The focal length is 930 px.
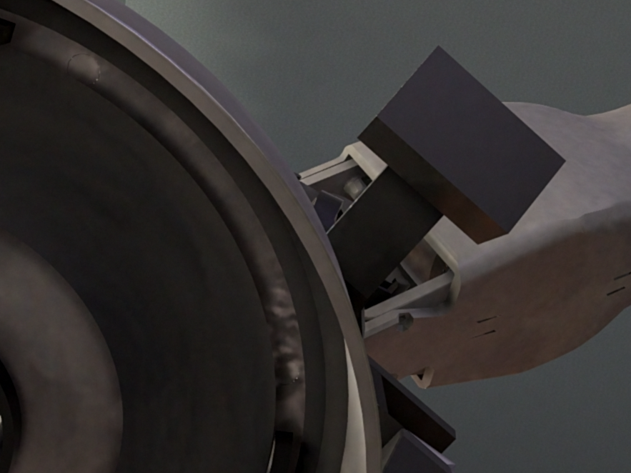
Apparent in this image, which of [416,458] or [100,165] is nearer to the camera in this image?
[100,165]

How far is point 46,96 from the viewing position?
0.468 feet

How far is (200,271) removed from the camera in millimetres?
151

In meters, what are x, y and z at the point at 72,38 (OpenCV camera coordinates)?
(-0.036, -0.029, 0.140)

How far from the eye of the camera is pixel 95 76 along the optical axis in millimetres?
143

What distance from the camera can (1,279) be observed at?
5.78 inches

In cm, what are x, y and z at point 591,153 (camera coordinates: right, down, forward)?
(11.9, -3.6, 39.4)

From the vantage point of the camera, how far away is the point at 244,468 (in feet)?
0.53

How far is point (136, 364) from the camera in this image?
0.15 meters

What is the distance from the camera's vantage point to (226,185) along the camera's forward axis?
149 millimetres

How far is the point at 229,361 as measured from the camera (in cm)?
15.5

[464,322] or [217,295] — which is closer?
[217,295]

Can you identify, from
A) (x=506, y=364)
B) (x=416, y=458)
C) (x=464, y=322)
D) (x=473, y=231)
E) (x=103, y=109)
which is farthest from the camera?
(x=506, y=364)

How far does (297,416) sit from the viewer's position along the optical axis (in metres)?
0.16

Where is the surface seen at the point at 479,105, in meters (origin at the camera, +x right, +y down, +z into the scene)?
(0.040, -0.032, 0.222)

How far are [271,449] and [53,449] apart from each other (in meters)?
0.04

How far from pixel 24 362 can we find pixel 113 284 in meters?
0.02

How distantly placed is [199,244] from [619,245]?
10.70 inches

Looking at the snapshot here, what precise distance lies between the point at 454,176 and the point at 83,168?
0.328ft

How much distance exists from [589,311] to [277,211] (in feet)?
0.94

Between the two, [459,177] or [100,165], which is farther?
[459,177]

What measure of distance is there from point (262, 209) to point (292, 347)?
2.5 centimetres

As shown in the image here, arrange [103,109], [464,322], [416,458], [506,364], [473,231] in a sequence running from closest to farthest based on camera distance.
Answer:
[103,109], [416,458], [473,231], [464,322], [506,364]
